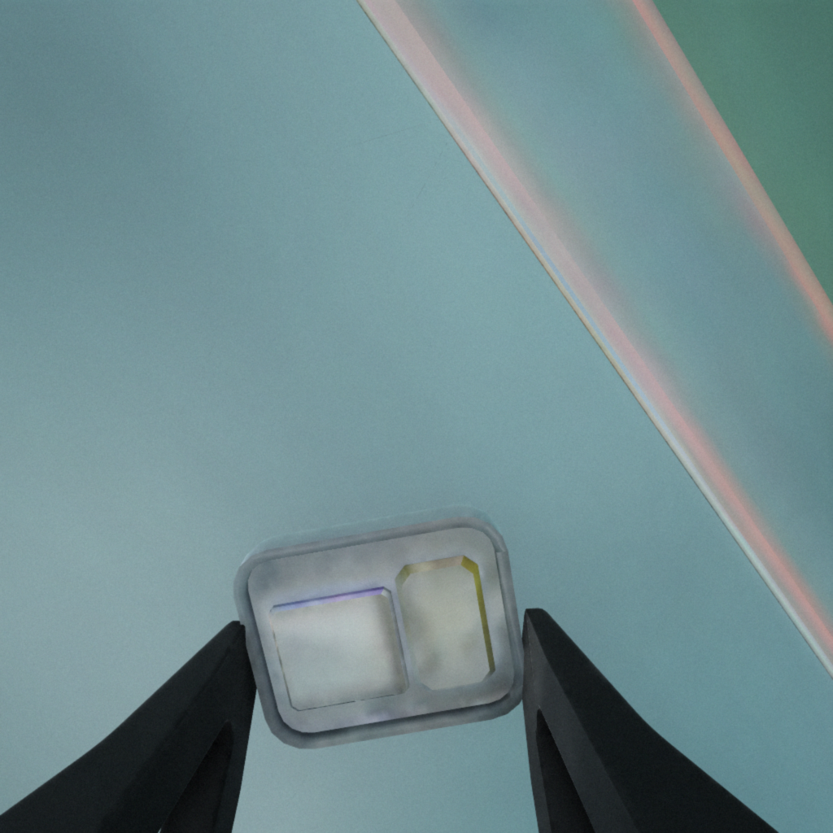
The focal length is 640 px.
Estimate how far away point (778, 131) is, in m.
0.127
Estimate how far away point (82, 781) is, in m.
0.065
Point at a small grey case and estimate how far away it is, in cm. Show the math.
Pixel: (369, 637)
Edge pixels: (247, 649), (516, 604)
Size in pixels = √((516 − 247)² + (649 − 604)²) = 273 px
Physical size ≈ 4.4 cm
Distance = focal length × physical size ÷ size in pixels = 640 × 4.4 ÷ 273 = 10.3 cm
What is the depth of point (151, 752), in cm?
7.0
